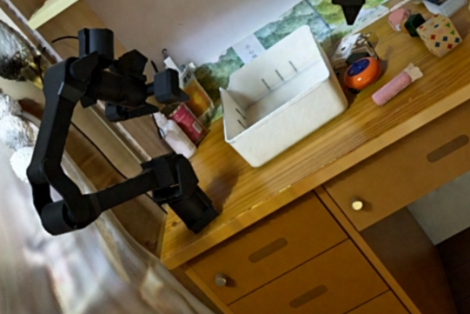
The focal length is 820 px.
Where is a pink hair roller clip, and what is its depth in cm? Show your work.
Position in the image: (395, 85)
Edge pixels: (376, 102), (418, 68)
Apparent span = √((418 − 376)² + (102 − 68)²) = 54 px
Actual span ≈ 10.6 cm
Depth = focal length × actual span / apparent span = 820 × 10.6 / 54 = 161.0 cm
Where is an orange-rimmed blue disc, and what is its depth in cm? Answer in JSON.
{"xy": [359, 70], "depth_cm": 168.0}
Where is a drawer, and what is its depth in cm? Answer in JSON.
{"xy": [329, 283], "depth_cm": 170.2}
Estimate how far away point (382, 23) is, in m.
1.87
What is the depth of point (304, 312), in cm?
173.5
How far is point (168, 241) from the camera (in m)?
1.66
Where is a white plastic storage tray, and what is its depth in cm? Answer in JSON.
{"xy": [257, 96], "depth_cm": 193.5}
